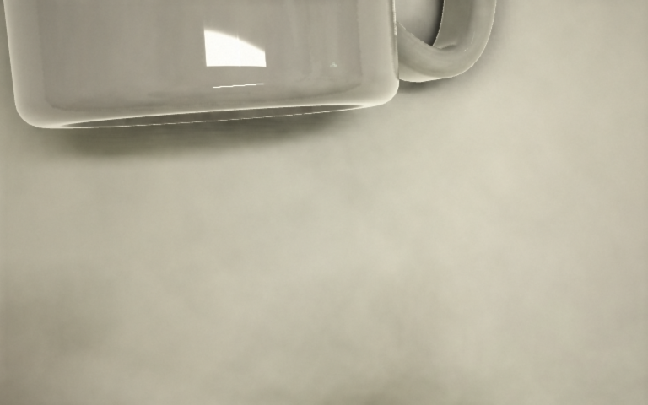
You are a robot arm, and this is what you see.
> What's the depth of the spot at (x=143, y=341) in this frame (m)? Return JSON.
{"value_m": 0.207}
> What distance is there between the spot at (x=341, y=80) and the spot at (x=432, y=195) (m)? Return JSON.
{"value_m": 0.084}
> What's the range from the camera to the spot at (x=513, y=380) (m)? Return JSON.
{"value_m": 0.214}
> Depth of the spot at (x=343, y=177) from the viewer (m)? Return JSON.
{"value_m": 0.206}
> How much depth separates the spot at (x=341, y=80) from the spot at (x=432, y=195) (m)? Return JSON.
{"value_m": 0.077}
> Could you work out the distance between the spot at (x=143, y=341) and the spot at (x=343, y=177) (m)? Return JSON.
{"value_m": 0.074}
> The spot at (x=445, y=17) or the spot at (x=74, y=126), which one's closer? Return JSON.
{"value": "spot at (x=74, y=126)"}
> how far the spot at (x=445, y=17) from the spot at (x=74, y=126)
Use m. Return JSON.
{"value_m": 0.101}
